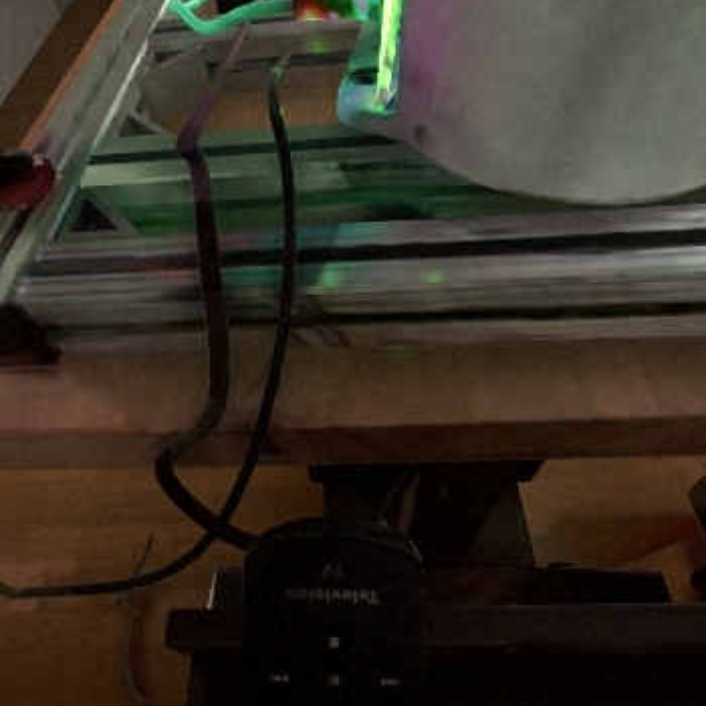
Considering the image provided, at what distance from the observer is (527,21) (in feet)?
0.479

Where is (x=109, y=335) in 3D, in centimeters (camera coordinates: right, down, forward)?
(-10.3, -0.8, 20.3)

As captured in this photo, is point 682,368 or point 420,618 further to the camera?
point 682,368

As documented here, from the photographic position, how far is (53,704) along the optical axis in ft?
2.385

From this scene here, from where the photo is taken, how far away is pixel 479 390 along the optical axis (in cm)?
20.3

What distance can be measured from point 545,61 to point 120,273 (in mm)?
164

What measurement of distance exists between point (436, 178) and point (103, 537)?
0.887 metres

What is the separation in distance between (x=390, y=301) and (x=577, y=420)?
82 mm

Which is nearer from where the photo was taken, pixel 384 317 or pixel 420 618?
pixel 420 618

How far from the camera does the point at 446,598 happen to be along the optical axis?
2.340 feet

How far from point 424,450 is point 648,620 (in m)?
0.123

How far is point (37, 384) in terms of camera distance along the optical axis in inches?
8.18

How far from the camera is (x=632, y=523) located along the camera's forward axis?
34.67 inches

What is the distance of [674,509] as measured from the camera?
894mm

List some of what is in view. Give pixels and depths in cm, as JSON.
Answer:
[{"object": "black remote control", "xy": [331, 634], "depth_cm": 13.7}]

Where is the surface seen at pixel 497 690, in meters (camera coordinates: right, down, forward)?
(0.078, 0.186, 0.297)

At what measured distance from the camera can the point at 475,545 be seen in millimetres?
761

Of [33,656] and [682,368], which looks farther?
[33,656]
